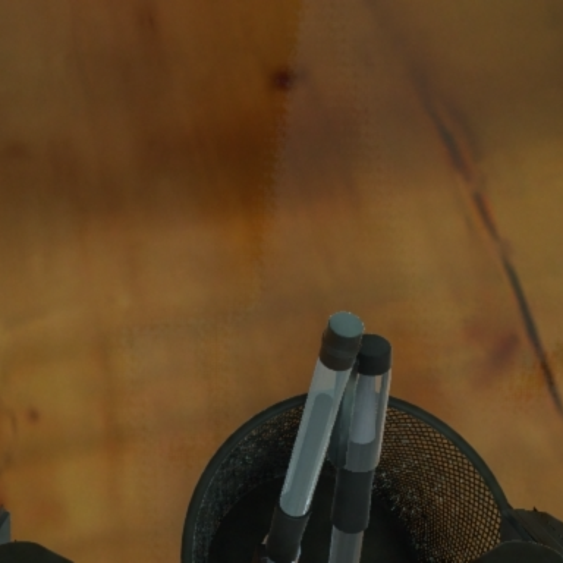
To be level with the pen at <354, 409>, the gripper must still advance 5.0 centimetres.
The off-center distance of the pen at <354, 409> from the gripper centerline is 2.9 centimetres to the right.
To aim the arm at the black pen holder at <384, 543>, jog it 5.5 centimetres to the right and 6.6 centimetres down.
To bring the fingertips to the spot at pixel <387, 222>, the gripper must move 6.5 centimetres to the right, 5.1 centimetres up and 20.4 centimetres forward.
